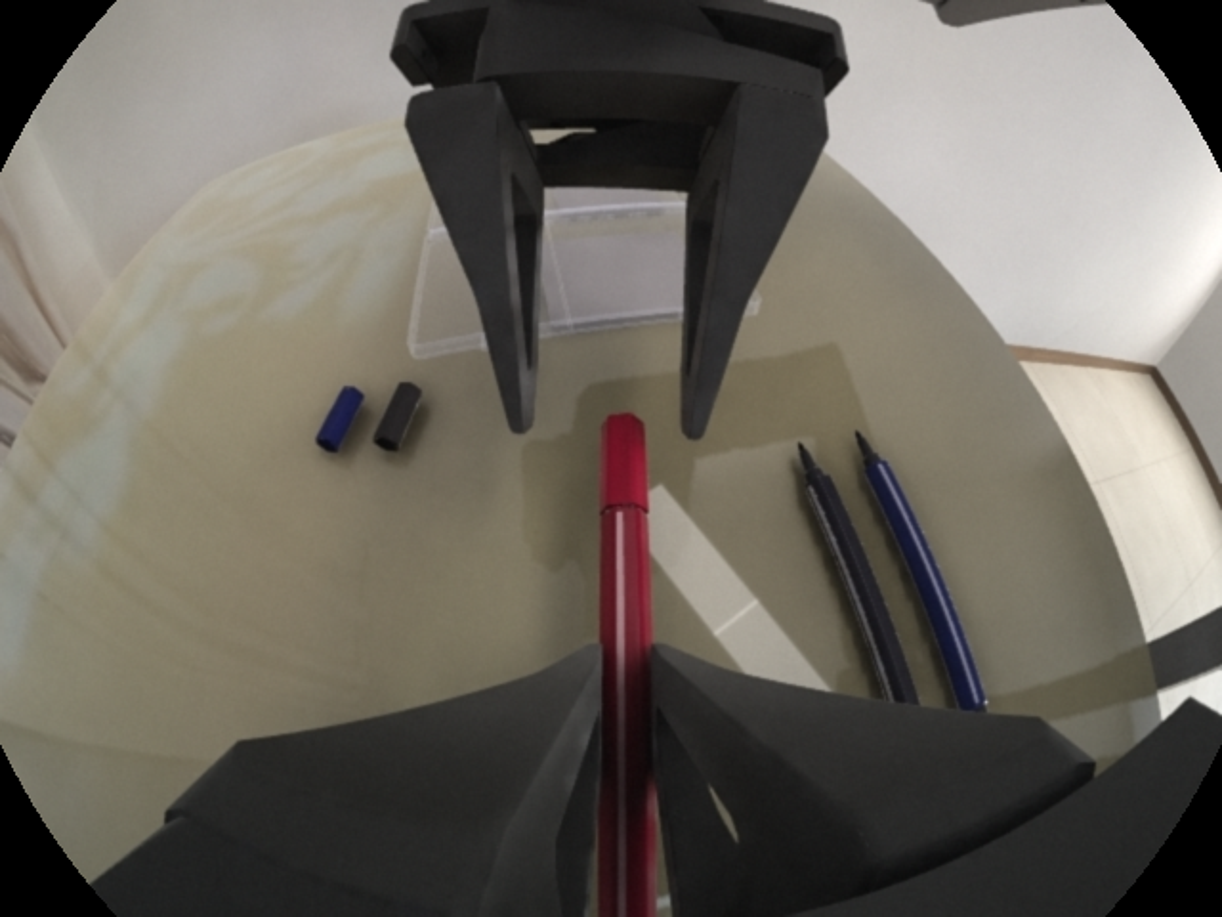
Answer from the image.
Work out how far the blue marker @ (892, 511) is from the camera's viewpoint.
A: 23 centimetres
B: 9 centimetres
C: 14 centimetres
C
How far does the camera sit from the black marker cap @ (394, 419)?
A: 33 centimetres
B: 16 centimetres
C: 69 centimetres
B
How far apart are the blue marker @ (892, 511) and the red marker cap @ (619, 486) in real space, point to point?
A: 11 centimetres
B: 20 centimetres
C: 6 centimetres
A
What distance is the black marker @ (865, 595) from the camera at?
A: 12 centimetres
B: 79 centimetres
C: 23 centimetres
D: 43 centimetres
A
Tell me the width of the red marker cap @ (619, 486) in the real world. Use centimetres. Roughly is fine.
1 centimetre
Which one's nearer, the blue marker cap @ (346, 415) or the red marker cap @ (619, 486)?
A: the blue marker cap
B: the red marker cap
B
